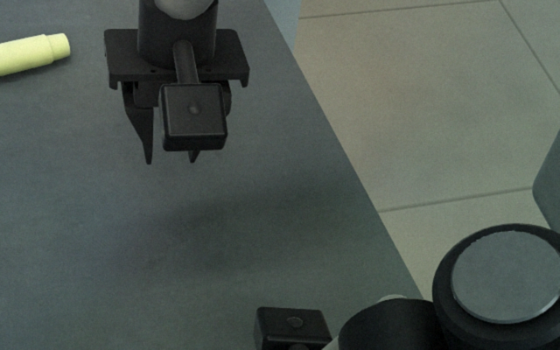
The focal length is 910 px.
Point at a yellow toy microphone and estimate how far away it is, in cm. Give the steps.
Position in the image: (21, 55)
Opposite edges: (29, 37), (36, 67)
Span in the image = √((36 − 29)² + (67 − 37)²) = 31 px
Real span ≈ 3.1 cm
Depth = focal length × real span ÷ span in the image = 910 × 3.1 ÷ 31 = 91.0 cm
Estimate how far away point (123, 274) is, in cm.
79.9
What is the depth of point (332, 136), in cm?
93.5
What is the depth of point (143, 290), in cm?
79.0
